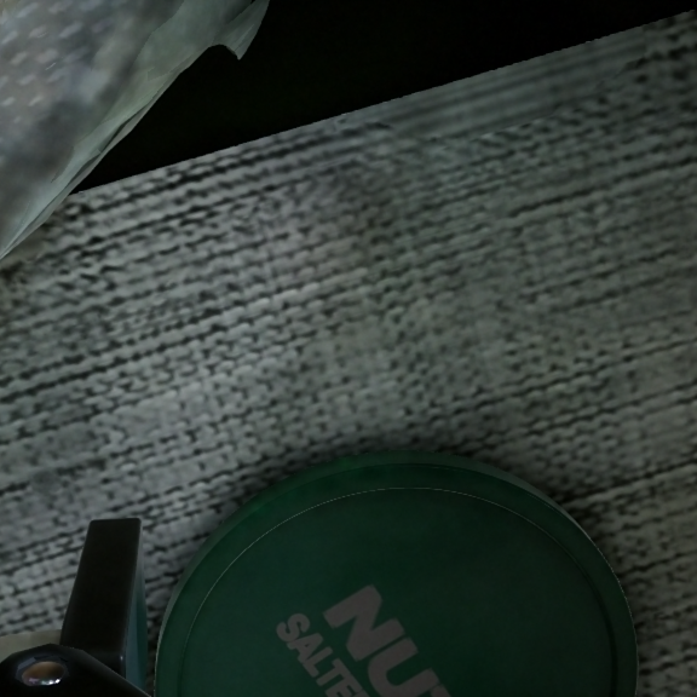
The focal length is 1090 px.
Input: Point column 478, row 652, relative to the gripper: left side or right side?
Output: Should be right.
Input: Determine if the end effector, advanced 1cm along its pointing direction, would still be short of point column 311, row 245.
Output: Yes
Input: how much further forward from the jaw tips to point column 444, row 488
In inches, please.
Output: About 0.5in, forward only.
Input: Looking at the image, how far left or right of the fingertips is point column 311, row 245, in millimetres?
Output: Just about 14mm to the left.
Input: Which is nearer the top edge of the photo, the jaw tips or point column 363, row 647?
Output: The jaw tips are nearer the top of the photo than point column 363, row 647.
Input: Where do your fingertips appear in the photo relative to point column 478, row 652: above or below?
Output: In the photo, the fingertips are above point column 478, row 652.
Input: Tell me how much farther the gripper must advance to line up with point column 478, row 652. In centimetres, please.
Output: 1.5cm ahead.
